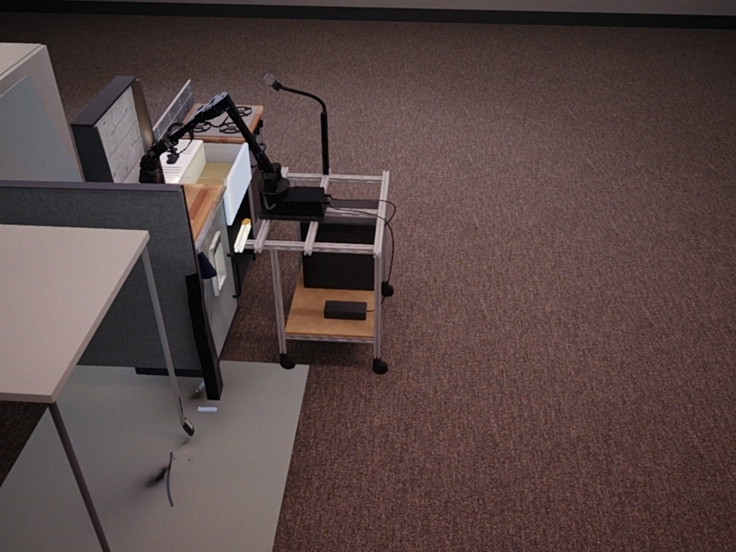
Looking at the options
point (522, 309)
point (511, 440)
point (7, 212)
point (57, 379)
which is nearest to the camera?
point (57, 379)

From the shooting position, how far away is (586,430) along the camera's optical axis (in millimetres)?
2188

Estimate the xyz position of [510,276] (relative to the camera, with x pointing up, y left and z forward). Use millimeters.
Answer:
(-1, -564, 2826)

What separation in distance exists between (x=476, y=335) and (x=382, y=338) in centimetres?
33.5

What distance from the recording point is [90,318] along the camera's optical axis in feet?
4.787

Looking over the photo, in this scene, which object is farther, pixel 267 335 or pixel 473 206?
pixel 473 206

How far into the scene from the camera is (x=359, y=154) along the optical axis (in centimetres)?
367.6

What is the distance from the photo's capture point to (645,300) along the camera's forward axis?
8.876 feet

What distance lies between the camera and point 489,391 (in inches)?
91.31

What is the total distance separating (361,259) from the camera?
2384 millimetres

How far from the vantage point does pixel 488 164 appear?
3589mm

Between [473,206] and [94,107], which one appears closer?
[94,107]

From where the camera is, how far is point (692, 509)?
196.1 cm

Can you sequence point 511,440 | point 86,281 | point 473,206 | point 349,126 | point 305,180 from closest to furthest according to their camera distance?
point 86,281 < point 511,440 < point 305,180 < point 473,206 < point 349,126

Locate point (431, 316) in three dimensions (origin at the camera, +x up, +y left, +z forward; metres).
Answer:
(-0.149, -0.233, 2.624)

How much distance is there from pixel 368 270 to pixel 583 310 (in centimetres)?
84.8

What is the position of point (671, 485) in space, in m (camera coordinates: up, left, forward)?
(-0.593, -0.859, 2.024)

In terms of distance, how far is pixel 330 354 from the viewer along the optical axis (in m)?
2.459

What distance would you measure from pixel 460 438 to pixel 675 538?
633mm

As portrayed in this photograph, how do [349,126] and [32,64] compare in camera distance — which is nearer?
[32,64]

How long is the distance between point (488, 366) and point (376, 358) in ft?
1.277

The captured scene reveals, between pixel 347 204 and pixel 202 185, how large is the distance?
1.578 ft

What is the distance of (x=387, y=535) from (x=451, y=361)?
2.310 ft
